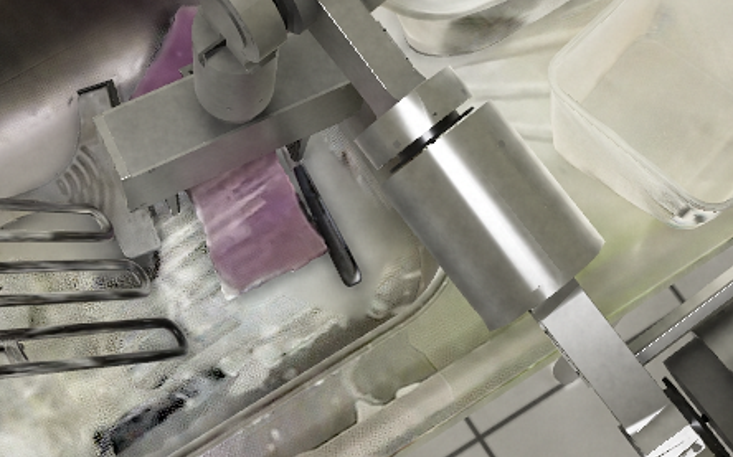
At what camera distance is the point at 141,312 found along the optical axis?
3.235 ft

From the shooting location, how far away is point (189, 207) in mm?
1015

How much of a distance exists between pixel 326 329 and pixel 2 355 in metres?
0.232

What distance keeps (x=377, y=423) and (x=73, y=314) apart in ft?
0.903

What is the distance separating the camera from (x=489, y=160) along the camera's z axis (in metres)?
0.658

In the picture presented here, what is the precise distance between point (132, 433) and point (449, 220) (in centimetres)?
38.6

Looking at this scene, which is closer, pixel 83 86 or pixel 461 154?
pixel 461 154

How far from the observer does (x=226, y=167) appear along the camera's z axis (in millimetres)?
881

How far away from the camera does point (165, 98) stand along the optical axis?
813mm

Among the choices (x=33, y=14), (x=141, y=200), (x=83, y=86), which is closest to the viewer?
(x=141, y=200)

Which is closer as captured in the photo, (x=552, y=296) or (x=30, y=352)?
(x=552, y=296)

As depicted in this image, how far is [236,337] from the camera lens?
3.218ft

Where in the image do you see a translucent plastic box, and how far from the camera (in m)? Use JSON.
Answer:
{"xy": [722, 117], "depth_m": 0.894}

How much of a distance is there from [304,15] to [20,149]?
42.3 centimetres

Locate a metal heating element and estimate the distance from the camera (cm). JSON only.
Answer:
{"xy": [15, 353], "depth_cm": 80.7}

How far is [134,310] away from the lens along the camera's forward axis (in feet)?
3.237

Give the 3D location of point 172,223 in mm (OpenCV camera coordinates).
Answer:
(-143, -4, 1010)

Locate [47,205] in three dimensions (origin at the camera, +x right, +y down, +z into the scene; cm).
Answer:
(-22.0, -1.6, 94.1)

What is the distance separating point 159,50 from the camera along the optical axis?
1.033m
